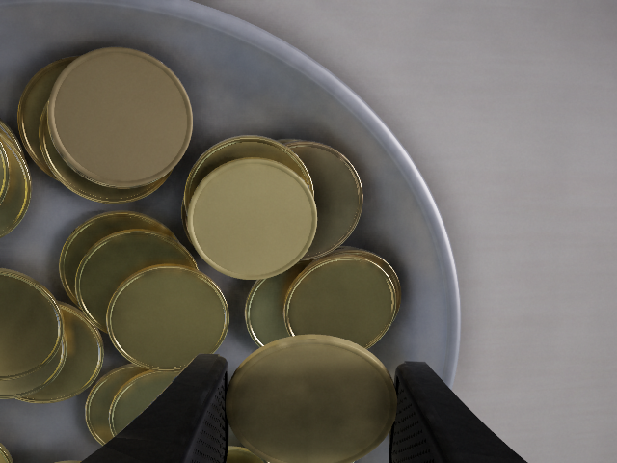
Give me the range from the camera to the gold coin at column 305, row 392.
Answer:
119 millimetres
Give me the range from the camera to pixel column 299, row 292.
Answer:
174 millimetres
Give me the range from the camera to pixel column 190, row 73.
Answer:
155 millimetres
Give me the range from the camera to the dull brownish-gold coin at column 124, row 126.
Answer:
150 millimetres
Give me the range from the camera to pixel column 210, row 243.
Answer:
161 millimetres
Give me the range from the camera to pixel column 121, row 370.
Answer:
180 millimetres
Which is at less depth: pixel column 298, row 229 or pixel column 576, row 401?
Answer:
Pixel column 298, row 229
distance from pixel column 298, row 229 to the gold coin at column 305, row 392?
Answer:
54 millimetres
